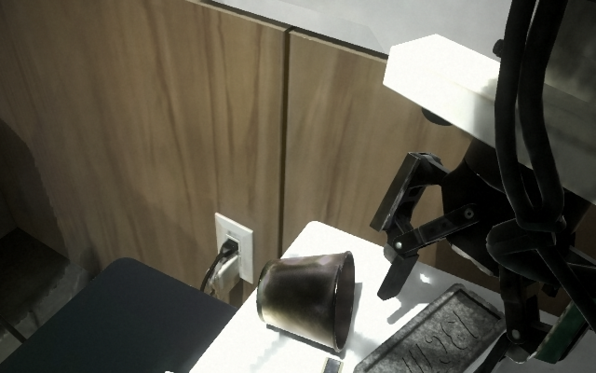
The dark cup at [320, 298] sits 13.8 inches from the camera.
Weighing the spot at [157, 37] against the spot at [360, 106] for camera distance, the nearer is the spot at [360, 106].
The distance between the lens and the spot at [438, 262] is 27.4 inches.
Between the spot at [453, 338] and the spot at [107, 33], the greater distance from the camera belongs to the spot at [107, 33].
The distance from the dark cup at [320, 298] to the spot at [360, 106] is 12.9 inches.
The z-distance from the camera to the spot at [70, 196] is 48.1 inches.
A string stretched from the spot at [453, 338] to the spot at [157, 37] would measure 23.4 inches.
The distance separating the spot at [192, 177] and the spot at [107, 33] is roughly 10.6 inches.
